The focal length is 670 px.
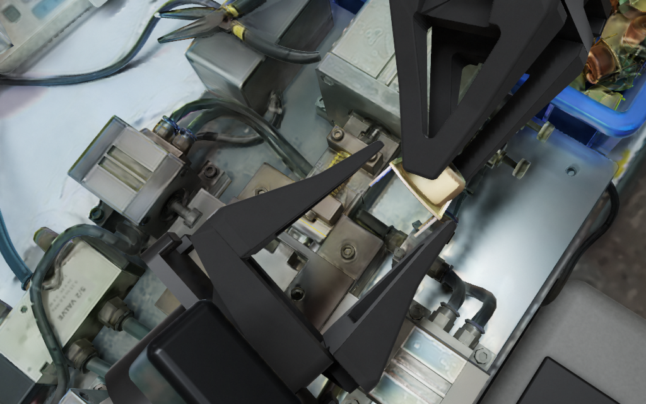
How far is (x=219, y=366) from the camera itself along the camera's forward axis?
6.86 inches

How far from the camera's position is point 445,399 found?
0.378m

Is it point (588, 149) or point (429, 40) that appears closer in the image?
point (429, 40)

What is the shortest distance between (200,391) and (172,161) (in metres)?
0.292

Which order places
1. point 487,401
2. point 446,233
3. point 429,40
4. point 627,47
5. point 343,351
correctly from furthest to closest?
point 487,401, point 627,47, point 429,40, point 446,233, point 343,351

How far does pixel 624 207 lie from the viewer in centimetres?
124.2

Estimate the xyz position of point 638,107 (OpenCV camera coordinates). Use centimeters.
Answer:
(21.5, -6.4, 45.9)

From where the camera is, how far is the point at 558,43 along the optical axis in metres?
0.280

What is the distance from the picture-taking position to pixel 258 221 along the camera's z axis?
0.252 metres

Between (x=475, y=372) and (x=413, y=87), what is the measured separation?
0.189 m

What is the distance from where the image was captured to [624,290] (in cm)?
119.9

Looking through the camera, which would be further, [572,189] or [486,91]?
[572,189]

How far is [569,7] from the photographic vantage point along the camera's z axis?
24.7 centimetres

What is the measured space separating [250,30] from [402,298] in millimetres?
277

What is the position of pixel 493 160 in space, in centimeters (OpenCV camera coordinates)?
(11.2, -2.8, 44.3)

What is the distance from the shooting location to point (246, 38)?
18.55 inches

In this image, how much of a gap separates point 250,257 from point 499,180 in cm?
25.8
